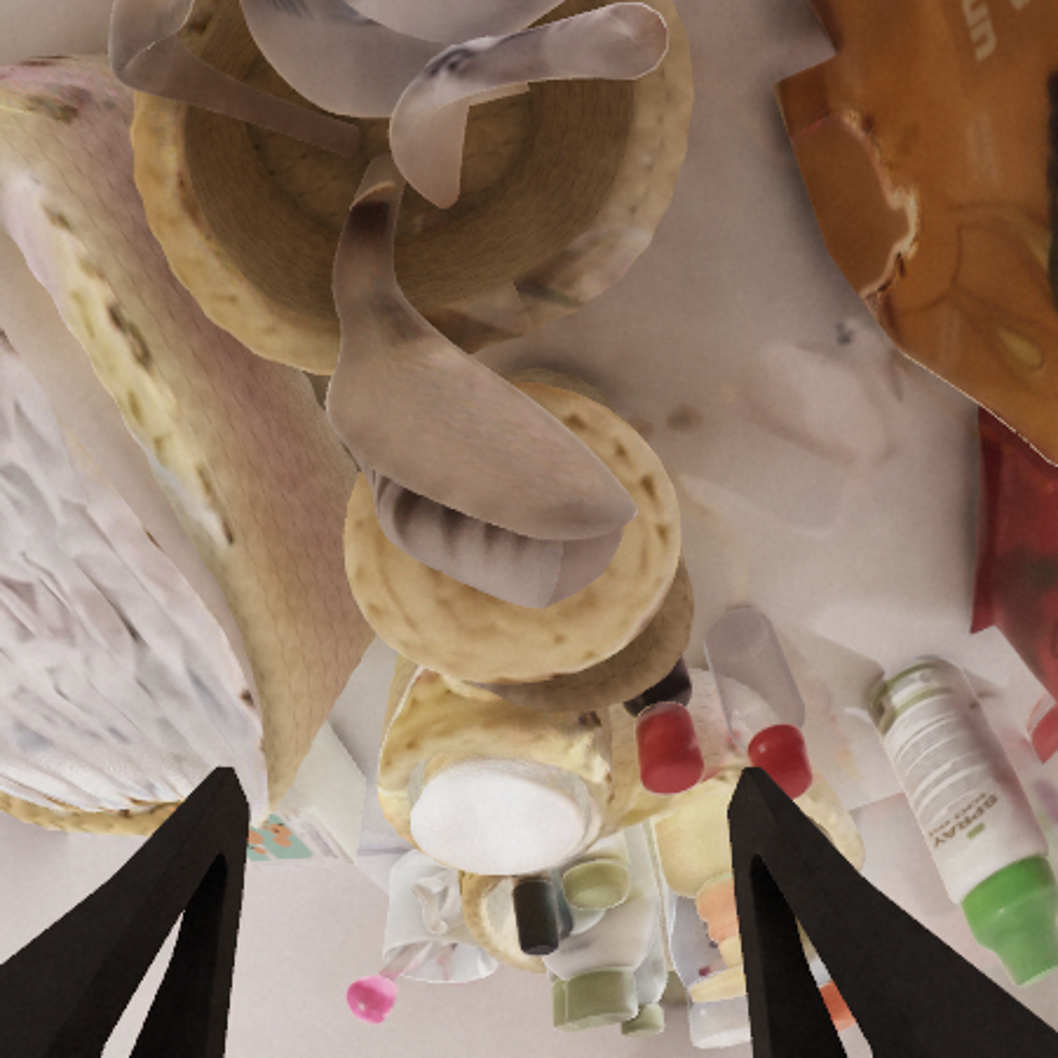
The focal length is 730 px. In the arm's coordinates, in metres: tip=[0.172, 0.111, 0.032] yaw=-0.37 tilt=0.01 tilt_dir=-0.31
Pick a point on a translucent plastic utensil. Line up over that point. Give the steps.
Translucent plastic utensil: at (446, 87)
Spot straight below the gripper: (486, 598)
Error right in the picture ≈ -0.005 m
Error up in the picture ≈ 0.106 m
Picture right, in the arm's axes = (cos(yaw), sin(yaw)) = (cos(-0.37), sin(-0.37)) = (0.932, -0.362)
Picture up, in the arm's axes = (-sin(yaw), cos(yaw)) = (0.362, 0.932)
Move = error right * picture right + error up * picture up = -0.005 * (0.932, -0.362) + 0.106 * (0.362, 0.932) = (0.034, 0.101) m
Goal = tip + move = (0.172, 0.111) + (0.034, 0.101) = (0.206, 0.212) m
Length of the move = sqrt(0.034^2 + 0.101^2) = 0.107 m
Lined up to begin with (within 0.02 m)? 0.107 >= 0.02, so no
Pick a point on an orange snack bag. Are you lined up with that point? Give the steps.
Orange snack bag: at (958, 205)
Spot straight below the gripper: (486, 598)
Error right in the picture ≈ 0.121 m
Error up in the picture ≈ 0.092 m
Picture right, in the arm's axes = (cos(yaw), sin(yaw)) = (cos(-0.37), sin(-0.37)) = (0.932, -0.362)
Picture up, in the arm's axes = (-sin(yaw), cos(yaw)) = (0.362, 0.932)
Move = error right * picture right + error up * picture up = 0.121 * (0.932, -0.362) + 0.092 * (0.362, 0.932) = (0.146, 0.042) m
Goal = tip + move = (0.172, 0.111) + (0.146, 0.042) = (0.318, 0.153) m
Length of the move = sqrt(0.146^2 + 0.042^2) = 0.152 m
Lined up (within 0.02 m)? 0.152 >= 0.02, so no
